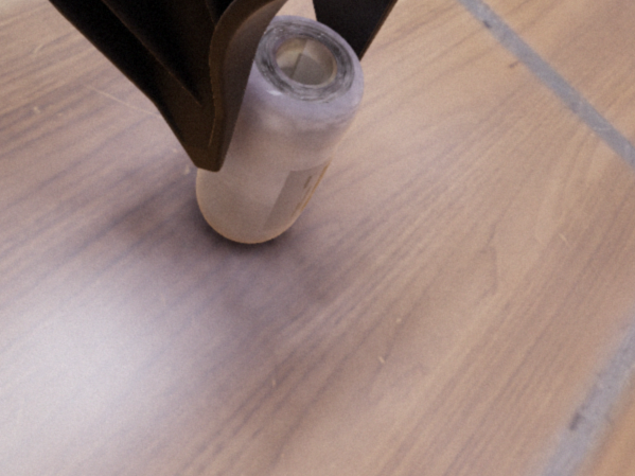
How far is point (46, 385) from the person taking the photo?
228 millimetres

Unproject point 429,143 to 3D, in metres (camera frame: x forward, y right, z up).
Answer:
(0.342, 0.065, 0.055)

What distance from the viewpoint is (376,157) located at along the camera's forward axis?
326mm

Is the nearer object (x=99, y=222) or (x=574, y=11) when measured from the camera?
(x=99, y=222)

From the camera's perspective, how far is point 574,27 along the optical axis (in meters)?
0.435

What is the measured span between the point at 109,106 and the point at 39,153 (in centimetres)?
4.1

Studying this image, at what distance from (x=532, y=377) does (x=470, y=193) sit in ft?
0.345

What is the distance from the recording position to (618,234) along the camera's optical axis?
35.8 centimetres

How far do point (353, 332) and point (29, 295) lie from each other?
0.140m

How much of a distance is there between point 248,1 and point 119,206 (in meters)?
0.179

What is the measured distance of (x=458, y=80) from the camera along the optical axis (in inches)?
14.68

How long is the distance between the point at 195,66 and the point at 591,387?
0.257 metres

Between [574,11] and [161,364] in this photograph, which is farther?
[574,11]

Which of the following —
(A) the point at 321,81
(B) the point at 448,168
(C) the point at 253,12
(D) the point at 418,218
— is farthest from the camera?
(B) the point at 448,168

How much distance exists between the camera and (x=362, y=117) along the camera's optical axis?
1.100 ft

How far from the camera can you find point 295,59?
0.702 ft

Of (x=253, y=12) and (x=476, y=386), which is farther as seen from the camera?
(x=476, y=386)

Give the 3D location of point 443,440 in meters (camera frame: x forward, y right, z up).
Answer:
(0.268, 0.057, -0.092)

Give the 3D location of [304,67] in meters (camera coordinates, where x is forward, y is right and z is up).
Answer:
(0.217, -0.005, 0.062)

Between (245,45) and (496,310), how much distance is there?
0.217 metres

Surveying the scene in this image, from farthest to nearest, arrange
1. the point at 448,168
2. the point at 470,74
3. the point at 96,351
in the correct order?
1. the point at 470,74
2. the point at 448,168
3. the point at 96,351

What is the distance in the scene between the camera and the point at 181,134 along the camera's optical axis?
0.196m

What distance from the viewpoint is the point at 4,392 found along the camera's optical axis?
0.223 m
